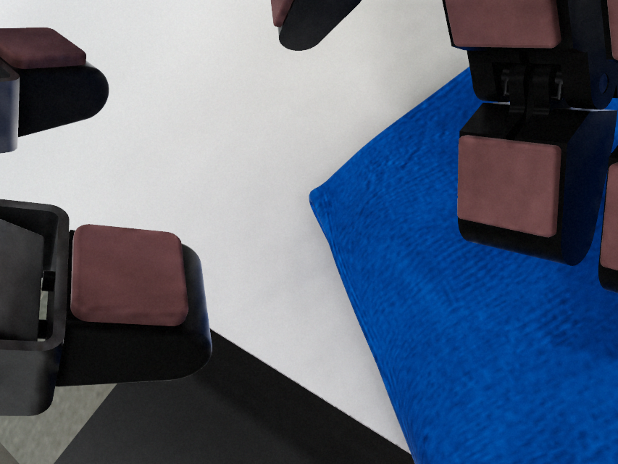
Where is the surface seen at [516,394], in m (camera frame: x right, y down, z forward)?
(0.052, 0.041, 0.188)

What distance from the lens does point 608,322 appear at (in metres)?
0.185

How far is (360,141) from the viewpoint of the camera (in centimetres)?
28.7

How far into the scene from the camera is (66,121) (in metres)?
0.204

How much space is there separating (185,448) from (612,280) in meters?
0.460

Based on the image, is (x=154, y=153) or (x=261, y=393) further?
(x=261, y=393)

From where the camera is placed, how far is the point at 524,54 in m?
0.156

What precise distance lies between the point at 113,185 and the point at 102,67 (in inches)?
3.33

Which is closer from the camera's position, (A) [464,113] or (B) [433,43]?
(A) [464,113]

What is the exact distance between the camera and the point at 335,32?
12.54 inches

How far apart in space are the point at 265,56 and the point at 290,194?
3.05 inches

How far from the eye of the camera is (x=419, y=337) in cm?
21.7

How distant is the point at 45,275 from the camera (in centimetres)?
13.6

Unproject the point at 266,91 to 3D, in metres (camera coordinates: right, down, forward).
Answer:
(-0.018, -0.061, 0.328)

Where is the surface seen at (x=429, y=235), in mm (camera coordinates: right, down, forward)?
(37, 1, 228)

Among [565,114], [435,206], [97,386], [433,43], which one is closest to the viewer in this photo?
[565,114]

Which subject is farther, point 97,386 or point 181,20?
point 97,386

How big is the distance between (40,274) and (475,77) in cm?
10.0

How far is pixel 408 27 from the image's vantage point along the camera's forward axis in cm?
29.6

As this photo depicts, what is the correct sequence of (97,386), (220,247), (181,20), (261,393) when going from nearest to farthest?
(220,247) < (181,20) < (261,393) < (97,386)

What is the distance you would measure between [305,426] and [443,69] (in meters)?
0.302

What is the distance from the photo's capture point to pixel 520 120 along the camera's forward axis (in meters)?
0.160

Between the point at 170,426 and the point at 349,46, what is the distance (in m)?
0.366
